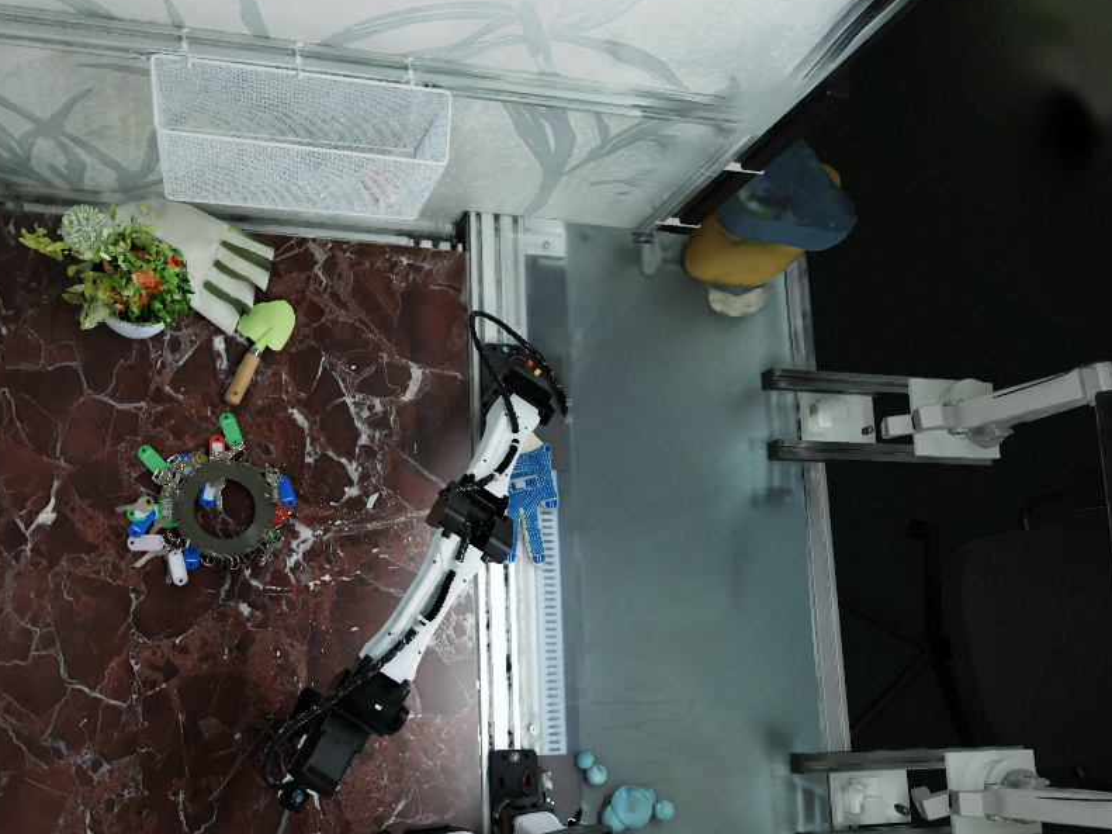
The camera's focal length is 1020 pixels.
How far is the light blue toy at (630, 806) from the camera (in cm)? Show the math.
Actual size: about 10.0 cm
Edge pixels: (601, 812), (667, 800)
Size in pixels = sqrt((667 - 601)^2 + (812 - 800)^2) = 67 px
Distance from the camera = focal length * actual size / size in pixels = 1020 * 10.0 / 67 = 152.2 cm
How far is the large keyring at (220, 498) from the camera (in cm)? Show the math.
Actual size: about 22.6 cm
Edge pixels: (128, 533), (282, 475)
Size in pixels = sqrt((282 - 128)^2 + (533 - 475)^2) = 165 px
Distance from the camera = focal length * actual size / size in pixels = 1020 * 22.6 / 165 = 139.7 cm
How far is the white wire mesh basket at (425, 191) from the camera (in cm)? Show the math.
Actual size: about 36.0 cm
Edge pixels: (153, 123), (448, 148)
Size in pixels = sqrt((448 - 153)^2 + (148 - 123)^2) = 296 px
Distance from the camera = focal length * actual size / size in pixels = 1020 * 36.0 / 296 = 124.1 cm
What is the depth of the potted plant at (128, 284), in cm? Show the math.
Actual size: about 18.7 cm
Edge pixels: (74, 206), (160, 330)
Size in pixels = sqrt((160 - 74)^2 + (330 - 206)^2) = 151 px
Distance from the camera = focal length * actual size / size in pixels = 1020 * 18.7 / 151 = 126.3 cm
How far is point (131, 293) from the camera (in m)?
1.252
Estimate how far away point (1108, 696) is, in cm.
208.3
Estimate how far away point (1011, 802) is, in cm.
143.1
